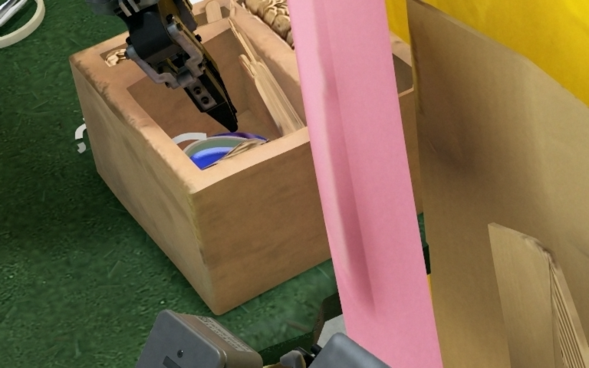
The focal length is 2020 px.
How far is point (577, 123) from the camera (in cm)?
115.9
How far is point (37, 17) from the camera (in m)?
1.655
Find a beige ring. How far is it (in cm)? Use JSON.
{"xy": [35, 20], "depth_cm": 165.3}
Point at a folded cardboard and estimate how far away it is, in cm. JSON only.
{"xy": [524, 284], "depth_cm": 126.5}
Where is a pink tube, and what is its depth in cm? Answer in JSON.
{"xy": [392, 273], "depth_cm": 130.3}
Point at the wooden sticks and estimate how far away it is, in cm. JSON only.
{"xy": [268, 90], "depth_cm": 140.2}
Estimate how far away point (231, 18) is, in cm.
142.2
